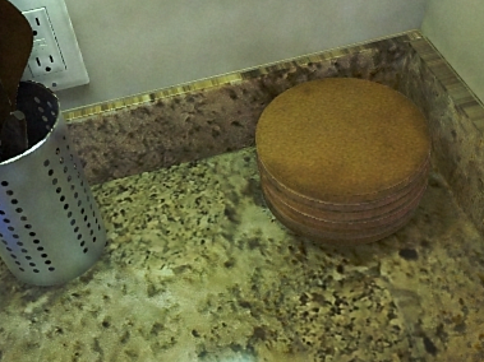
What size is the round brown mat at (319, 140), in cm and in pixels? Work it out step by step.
True size: about 17.8 cm
Edges: (255, 140), (431, 140)
Size in pixels = 431 - 255 = 176 px
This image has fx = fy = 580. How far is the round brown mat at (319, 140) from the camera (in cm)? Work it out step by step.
Distance from the camera = focal length * true size / size in pixels = 580 * 17.8 / 176 = 58.7 cm
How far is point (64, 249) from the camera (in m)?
0.583
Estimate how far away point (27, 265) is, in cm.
59.0
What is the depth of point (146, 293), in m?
0.604
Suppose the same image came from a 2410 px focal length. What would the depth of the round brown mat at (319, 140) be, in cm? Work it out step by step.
Distance from the camera = focal length * true size / size in pixels = 2410 * 17.8 / 176 = 243.7 cm
